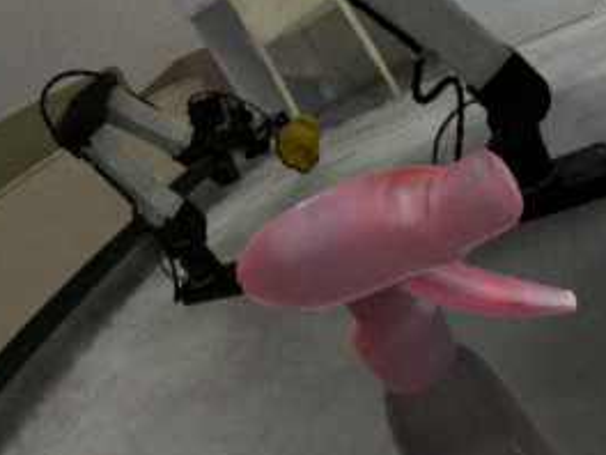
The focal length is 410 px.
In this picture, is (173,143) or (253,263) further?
(173,143)

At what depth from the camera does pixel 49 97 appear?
1.594m

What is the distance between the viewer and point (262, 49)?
1320 millimetres

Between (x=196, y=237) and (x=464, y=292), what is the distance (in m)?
0.642

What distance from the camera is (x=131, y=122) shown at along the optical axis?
656 mm

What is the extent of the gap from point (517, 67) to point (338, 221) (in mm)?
328

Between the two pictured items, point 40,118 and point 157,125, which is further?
point 40,118

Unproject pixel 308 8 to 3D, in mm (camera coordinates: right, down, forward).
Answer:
(9, -692, 1168)

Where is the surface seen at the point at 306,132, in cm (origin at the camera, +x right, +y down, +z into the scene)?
(0.7, -22.4, 94.4)

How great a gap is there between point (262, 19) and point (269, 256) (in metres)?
1.369

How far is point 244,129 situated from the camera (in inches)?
33.67

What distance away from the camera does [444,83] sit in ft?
1.314

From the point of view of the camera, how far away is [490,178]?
6.3cm

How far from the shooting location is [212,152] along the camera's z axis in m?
0.767

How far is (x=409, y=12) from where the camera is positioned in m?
0.325

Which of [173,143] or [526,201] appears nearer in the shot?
[526,201]

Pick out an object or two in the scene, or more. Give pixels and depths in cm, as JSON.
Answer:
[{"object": "yellow cloth", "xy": [290, 148], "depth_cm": 93.0}]

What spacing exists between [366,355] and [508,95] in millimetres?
307
